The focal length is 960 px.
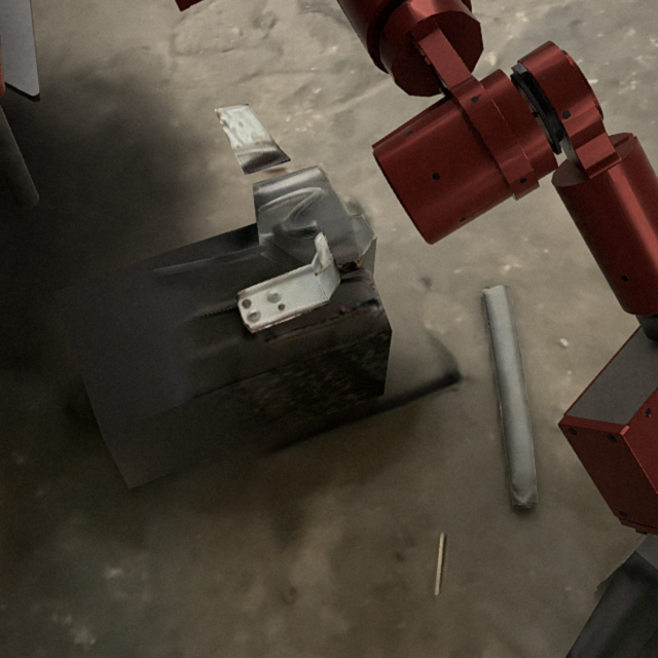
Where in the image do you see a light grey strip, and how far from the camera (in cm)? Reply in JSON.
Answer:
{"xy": [516, 406], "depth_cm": 80.2}

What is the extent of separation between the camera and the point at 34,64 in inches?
32.67

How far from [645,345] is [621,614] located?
0.832 ft

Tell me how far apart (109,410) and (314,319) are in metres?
0.162

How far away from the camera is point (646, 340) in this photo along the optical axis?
0.491 m

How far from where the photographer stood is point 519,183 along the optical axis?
1.420 ft

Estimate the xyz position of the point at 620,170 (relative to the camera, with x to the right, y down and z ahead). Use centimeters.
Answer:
(13.2, -7.2, 43.6)

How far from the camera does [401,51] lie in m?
0.481

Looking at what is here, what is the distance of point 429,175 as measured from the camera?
0.429 meters

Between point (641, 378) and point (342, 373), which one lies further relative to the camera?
point (342, 373)

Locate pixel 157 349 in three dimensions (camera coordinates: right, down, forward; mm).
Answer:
(-124, 15, 699)

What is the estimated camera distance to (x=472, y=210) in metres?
0.441

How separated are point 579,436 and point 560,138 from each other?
5.68 inches

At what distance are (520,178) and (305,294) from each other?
0.283m

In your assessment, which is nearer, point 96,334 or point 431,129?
point 431,129

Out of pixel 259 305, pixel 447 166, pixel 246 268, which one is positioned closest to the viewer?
pixel 447 166

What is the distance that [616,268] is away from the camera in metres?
0.462

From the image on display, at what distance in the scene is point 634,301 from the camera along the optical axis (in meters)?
0.469
